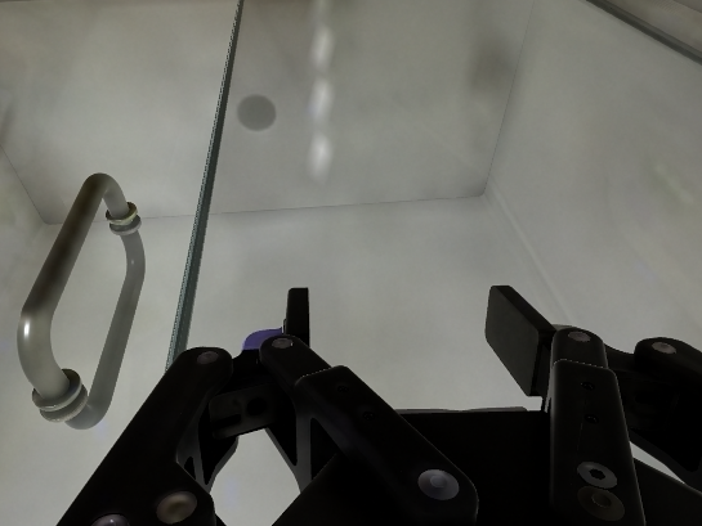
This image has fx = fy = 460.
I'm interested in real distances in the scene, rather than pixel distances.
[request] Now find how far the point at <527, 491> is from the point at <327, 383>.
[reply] roughly 0.040 m
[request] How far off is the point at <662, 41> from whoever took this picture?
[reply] roughly 0.819 m
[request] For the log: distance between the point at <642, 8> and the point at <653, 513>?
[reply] roughly 1.078 m
